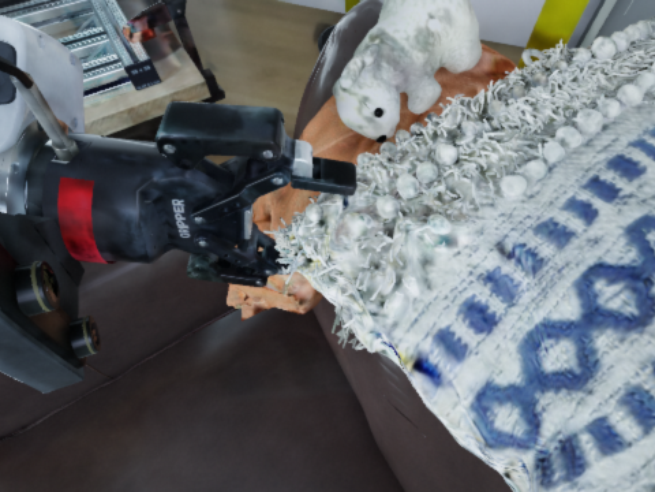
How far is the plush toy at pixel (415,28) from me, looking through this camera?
The distance from the camera to the plush toy at pixel (415,28) is 340 mm.
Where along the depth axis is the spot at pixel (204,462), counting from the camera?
The distance from the camera to the spot at pixel (204,462) is 542 mm.
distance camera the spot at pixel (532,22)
By my estimate, the spot at pixel (532,22) is 1698 mm from the camera.
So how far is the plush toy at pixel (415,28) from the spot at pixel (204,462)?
In the real scene, the plush toy at pixel (415,28) and the spot at pixel (204,462) are separated by 588 mm, point to point.
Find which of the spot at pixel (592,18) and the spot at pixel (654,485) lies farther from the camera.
Of the spot at pixel (592,18) and the spot at pixel (654,485), the one farther from the camera is the spot at pixel (592,18).
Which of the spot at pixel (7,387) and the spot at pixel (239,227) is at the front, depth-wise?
Between the spot at pixel (7,387) and the spot at pixel (239,227), the one closer to the camera is the spot at pixel (239,227).
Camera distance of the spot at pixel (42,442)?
The distance from the camera to the spot at pixel (42,442) is 614 mm.
